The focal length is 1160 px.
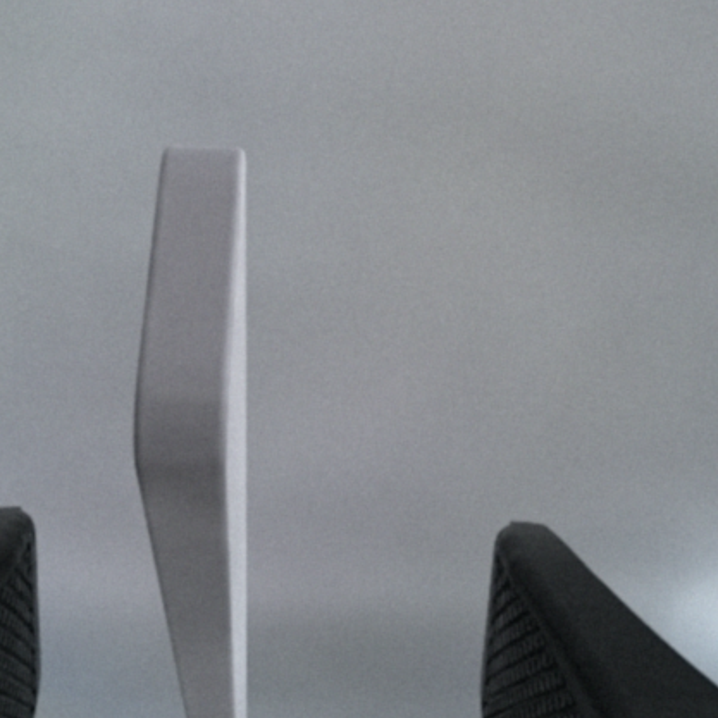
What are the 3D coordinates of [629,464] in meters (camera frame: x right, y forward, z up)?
(0.210, 0.927, -0.080)

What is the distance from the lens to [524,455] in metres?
0.92

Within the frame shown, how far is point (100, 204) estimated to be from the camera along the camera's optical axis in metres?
0.76

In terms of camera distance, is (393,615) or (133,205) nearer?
(133,205)

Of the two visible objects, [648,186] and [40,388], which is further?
[40,388]

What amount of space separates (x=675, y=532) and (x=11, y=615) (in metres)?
0.93

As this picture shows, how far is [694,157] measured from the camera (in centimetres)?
75.3

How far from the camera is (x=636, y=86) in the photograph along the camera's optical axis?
718 mm

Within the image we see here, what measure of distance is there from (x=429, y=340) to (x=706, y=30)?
0.931ft

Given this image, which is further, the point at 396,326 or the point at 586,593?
the point at 396,326

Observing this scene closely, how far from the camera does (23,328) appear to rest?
2.685 ft

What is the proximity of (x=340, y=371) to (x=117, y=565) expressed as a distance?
276 millimetres

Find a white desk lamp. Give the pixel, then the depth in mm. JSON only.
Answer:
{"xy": [209, 262], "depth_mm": 107}

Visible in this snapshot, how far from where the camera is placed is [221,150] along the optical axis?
0.12 m

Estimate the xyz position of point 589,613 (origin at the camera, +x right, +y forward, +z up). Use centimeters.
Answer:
(1.8, 9.7, -2.0)

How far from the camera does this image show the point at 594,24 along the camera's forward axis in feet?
2.27

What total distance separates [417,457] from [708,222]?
0.28 m

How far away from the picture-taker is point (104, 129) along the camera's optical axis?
0.72 meters
